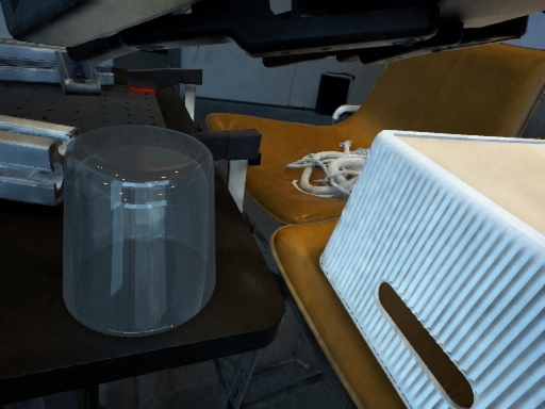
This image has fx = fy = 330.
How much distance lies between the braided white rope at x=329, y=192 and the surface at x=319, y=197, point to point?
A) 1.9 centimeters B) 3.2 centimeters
A) 1.9 centimeters
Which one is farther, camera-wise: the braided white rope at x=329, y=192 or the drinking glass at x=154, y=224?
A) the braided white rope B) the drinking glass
A) the braided white rope
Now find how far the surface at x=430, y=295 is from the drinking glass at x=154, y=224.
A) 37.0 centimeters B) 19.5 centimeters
B) 19.5 centimeters
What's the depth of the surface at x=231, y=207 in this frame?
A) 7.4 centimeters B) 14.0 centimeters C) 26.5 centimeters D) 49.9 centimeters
C) 26.5 centimeters
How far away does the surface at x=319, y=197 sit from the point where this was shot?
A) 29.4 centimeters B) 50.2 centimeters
B) 50.2 centimeters
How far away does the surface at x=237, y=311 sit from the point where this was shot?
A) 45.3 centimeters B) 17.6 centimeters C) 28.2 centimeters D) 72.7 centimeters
B) 17.6 centimeters
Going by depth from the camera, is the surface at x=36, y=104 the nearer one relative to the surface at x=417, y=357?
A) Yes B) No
B) No
